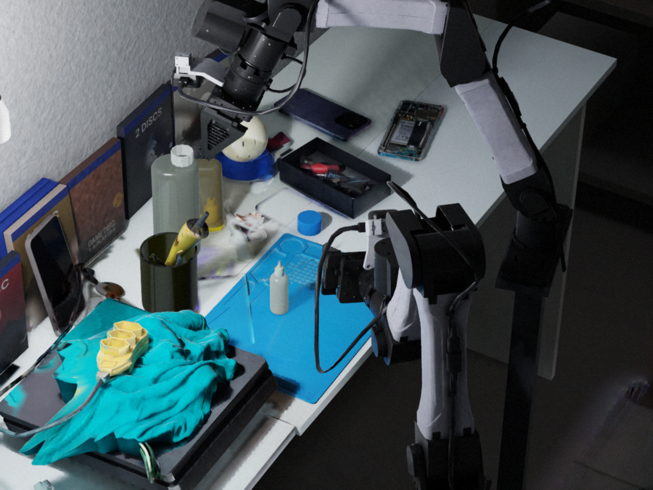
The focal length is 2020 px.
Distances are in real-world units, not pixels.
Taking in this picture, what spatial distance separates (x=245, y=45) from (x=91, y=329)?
1.458ft

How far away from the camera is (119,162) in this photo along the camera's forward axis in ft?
9.783

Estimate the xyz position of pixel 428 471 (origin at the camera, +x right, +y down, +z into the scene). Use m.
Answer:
(0.126, 0.279, 2.477)

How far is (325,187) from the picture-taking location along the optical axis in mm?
3111

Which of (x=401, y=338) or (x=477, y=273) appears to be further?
(x=401, y=338)

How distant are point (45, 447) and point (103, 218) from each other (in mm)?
522

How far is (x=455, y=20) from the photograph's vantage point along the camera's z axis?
2735 mm

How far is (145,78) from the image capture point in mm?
3051

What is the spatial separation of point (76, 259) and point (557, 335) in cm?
124.9

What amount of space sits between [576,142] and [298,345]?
937mm

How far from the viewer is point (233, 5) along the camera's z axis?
107.71 inches

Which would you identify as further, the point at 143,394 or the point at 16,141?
the point at 16,141

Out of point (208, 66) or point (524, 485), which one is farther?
point (524, 485)

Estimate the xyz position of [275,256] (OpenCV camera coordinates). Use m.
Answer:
(-0.076, 0.018, 3.023)

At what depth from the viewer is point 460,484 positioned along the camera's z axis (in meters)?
2.509

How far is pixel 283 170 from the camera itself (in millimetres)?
3162

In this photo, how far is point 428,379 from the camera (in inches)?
96.47
